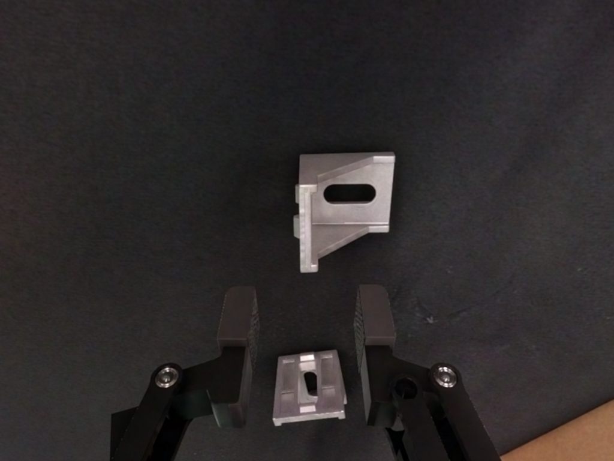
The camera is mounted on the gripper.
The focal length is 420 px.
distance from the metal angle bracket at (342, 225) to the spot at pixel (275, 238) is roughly 3.4 cm
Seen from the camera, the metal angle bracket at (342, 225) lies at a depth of 18.5 cm.
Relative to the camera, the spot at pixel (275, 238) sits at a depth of 20.0 cm.
